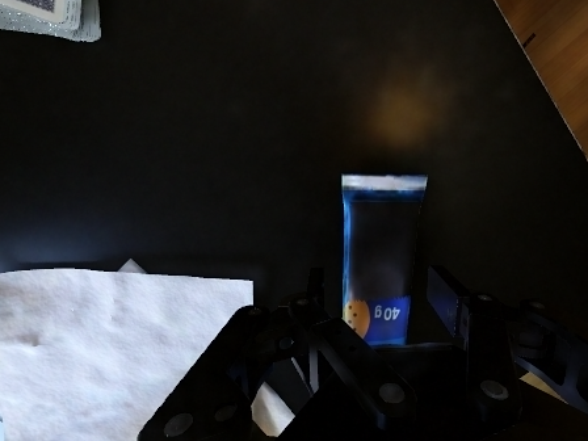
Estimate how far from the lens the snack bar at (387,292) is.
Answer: Roughly 164 mm.
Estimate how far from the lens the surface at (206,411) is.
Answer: Roughly 72 mm.
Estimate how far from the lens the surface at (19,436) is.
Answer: Roughly 223 mm.
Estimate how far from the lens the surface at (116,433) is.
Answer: Roughly 219 mm.
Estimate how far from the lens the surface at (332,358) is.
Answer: Roughly 81 mm.
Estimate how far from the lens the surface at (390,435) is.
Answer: Roughly 61 mm.
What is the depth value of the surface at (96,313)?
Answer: Roughly 201 mm.
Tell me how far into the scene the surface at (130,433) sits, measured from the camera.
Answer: Roughly 218 mm.
